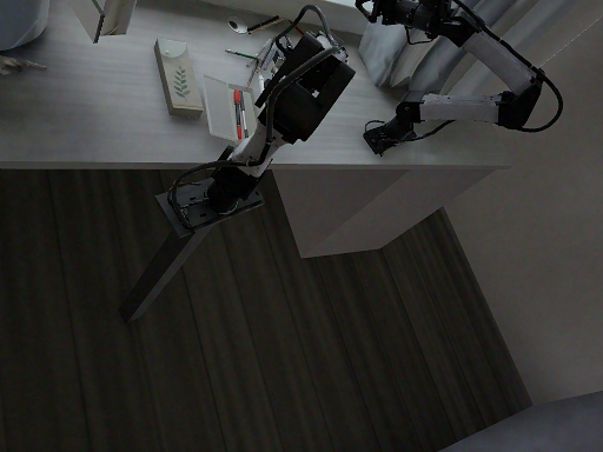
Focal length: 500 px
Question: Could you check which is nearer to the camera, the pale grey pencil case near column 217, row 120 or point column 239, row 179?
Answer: point column 239, row 179

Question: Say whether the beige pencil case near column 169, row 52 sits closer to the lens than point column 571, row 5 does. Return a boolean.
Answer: true

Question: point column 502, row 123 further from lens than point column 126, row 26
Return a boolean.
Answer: true

